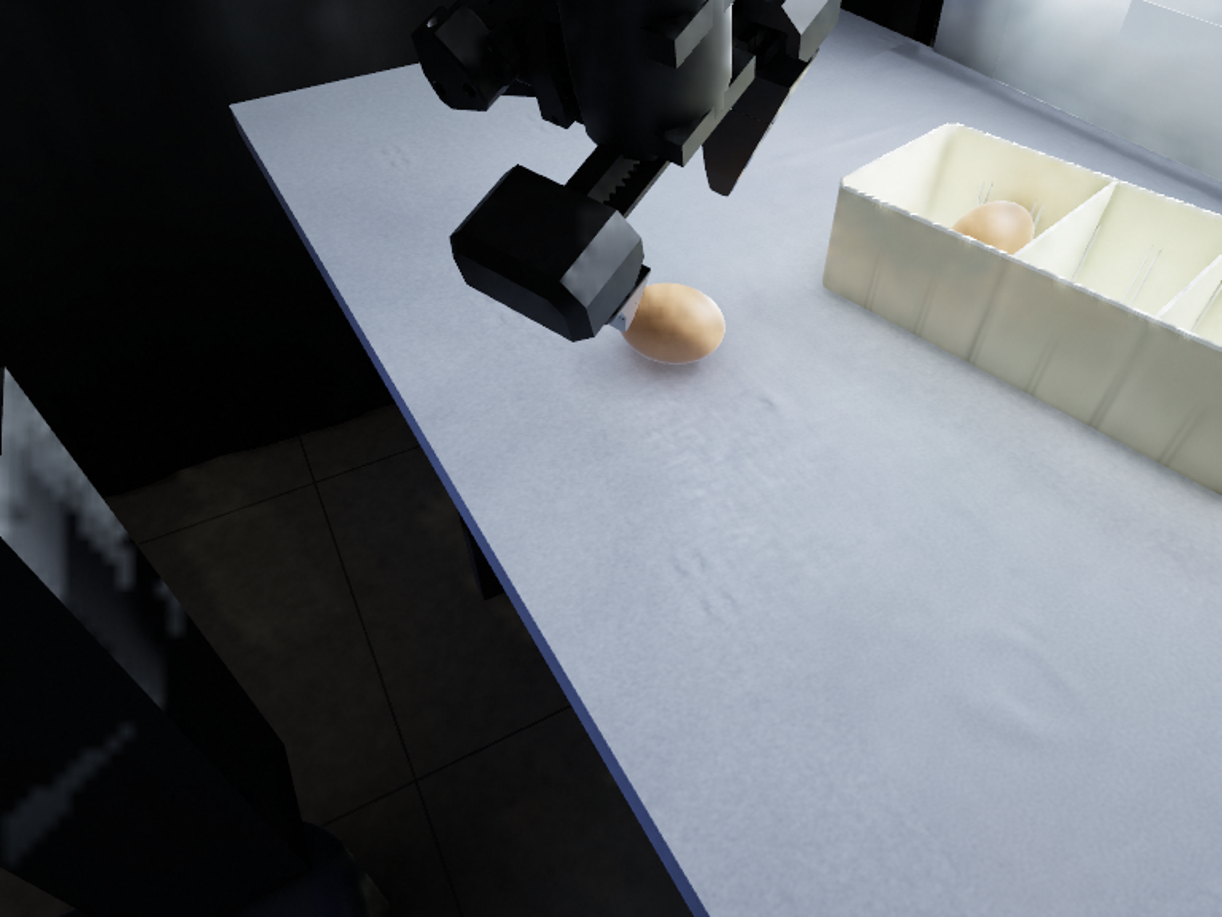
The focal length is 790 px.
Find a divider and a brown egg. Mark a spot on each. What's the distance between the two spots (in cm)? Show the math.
Divider: at (1060, 252), depth ≈ 43.5 cm
Brown egg: at (659, 317), depth ≈ 41.3 cm
Difference across the image ≈ 22.7 cm
Depth difference = 43.5 − 41.3 = 2.2 cm
Distance = √(difference across the image² + depth difference²) = √(22.7² + 2.2²) = 22.8 cm
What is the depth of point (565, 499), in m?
0.375
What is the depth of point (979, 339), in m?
0.423
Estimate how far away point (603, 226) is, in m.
0.264
